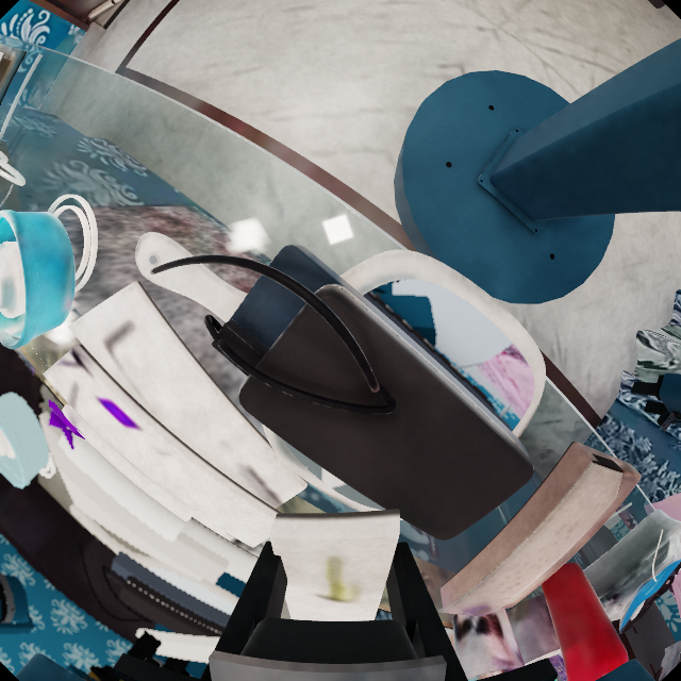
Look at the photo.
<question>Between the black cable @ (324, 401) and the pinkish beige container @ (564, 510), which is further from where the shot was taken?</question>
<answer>The pinkish beige container</answer>
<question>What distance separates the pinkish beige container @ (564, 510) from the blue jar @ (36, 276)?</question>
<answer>368mm</answer>
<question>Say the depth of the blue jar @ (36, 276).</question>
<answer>130mm</answer>
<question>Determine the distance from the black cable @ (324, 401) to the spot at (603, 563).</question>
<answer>369mm</answer>
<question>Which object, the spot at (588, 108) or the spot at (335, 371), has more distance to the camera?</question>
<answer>The spot at (588, 108)</answer>
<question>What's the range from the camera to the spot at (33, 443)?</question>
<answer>158mm</answer>
